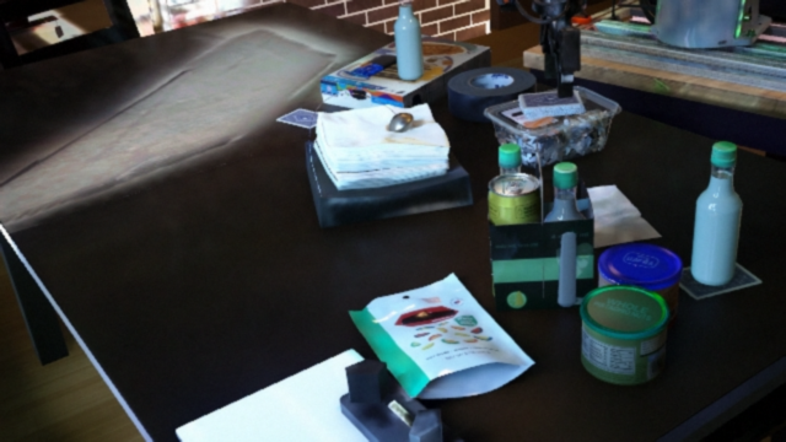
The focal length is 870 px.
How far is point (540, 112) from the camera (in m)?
1.313
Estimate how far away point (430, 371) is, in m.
0.848
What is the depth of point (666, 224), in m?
1.134
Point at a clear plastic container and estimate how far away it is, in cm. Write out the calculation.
Position in the image: (554, 143)
Edges: (497, 140), (619, 112)
Size in pixels = √((619 - 497)² + (140 - 112)²) = 125 px
Real size ≈ 18.8 cm
Distance from the camera = focal length × real size / size in pixels = 870 × 18.8 / 125 = 130.8 cm
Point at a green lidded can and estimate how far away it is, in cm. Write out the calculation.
Position in the image: (618, 364)
Edges: (581, 351), (664, 357)
Size in pixels = √((664 - 581)² + (357 - 351)²) = 83 px
Real size ≈ 8.1 cm
Distance from the camera = focal length × real size / size in pixels = 870 × 8.1 / 83 = 84.9 cm
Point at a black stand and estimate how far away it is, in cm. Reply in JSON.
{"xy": [383, 199], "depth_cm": 120.3}
